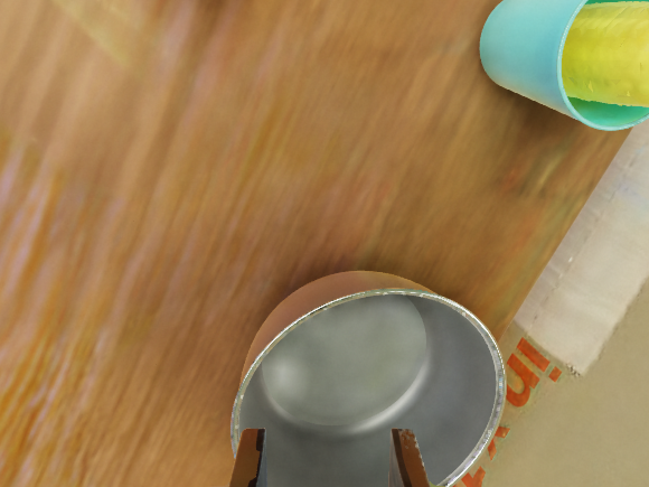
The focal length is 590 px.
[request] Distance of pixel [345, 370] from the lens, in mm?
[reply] The camera is 291 millimeters from pixel [345, 370].
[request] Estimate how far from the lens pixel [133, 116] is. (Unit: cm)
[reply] 22.8 centimeters.
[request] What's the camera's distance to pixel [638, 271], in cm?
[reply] 28.1 centimeters from the camera.
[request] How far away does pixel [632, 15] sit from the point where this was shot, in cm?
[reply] 17.9 centimeters.
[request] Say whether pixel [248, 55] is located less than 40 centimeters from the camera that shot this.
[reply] yes
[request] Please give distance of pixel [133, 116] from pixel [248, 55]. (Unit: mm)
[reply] Around 51 millimeters.
